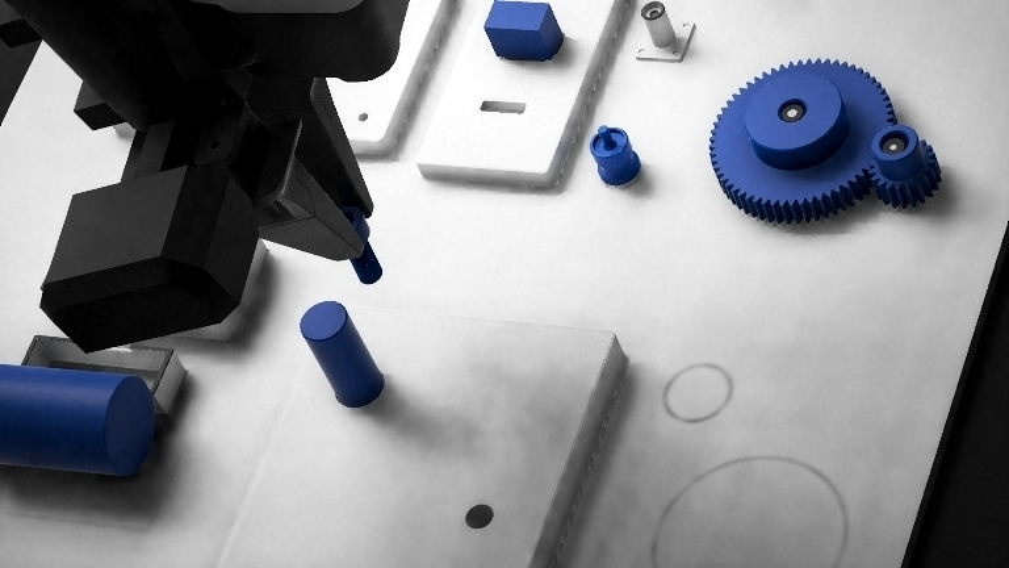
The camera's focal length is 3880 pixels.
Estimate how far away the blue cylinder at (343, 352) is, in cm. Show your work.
True span ≈ 1.6 cm
Opposite edges: (319, 366), (363, 342)
Apparent span = √((363 − 319)² + (366 − 342)²) = 50 px
Depth = focal length × true span ÷ apparent span = 3880 × 1.6 ÷ 50 = 124.2 cm
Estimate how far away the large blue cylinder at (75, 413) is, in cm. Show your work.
True span ≈ 3.3 cm
Opposite edges: (71, 470), (79, 371)
Apparent span = √((79 − 71)² + (470 − 371)²) = 99 px
Depth = focal length × true span ÷ apparent span = 3880 × 3.3 ÷ 99 = 129.3 cm
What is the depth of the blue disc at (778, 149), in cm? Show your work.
True span ≈ 6.2 cm
Opposite edges: (714, 171), (894, 111)
Apparent span = √((894 − 714)² + (171 − 111)²) = 190 px
Depth = focal length × true span ÷ apparent span = 3880 × 6.2 ÷ 190 = 126.6 cm
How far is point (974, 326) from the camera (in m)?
1.219
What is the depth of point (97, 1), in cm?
112.4
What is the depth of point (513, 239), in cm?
129.9
